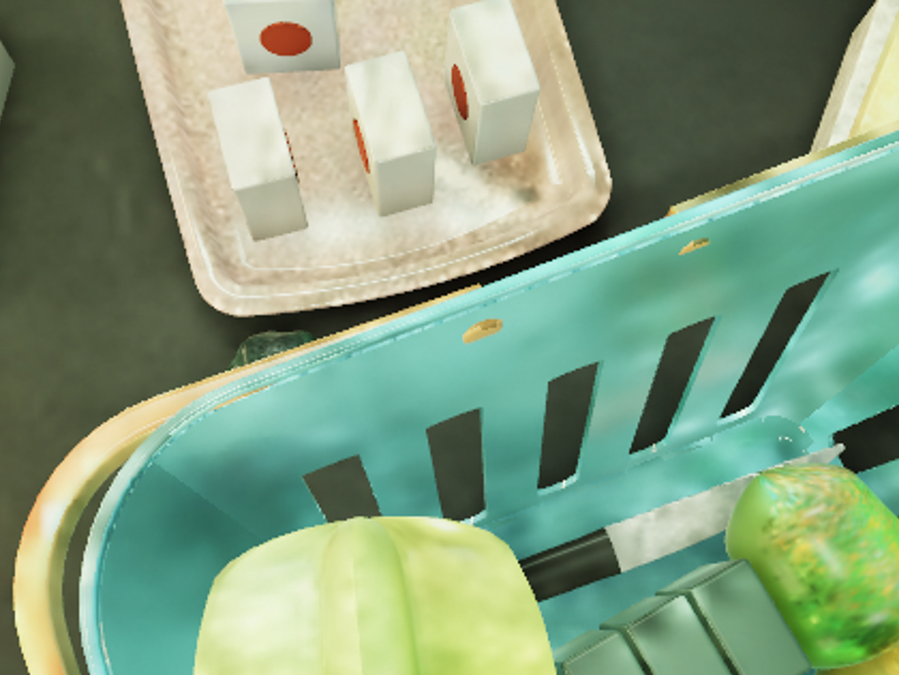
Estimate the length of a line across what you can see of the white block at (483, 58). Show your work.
Real span ≈ 5.1 cm
Edge pixels: (466, 6), (515, 154)
Span in the image = √((515 - 466)² + (154 - 6)²) = 156 px
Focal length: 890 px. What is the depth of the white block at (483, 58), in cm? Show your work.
Distance = focal length × real span / span in the image = 890 × 5.1 / 156 = 29.1 cm
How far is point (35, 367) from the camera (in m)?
0.31
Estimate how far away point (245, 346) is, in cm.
29.7
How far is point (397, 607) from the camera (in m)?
0.10
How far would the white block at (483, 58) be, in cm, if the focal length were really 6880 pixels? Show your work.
Distance = focal length × real span / span in the image = 6880 × 5.1 / 156 = 224.9 cm
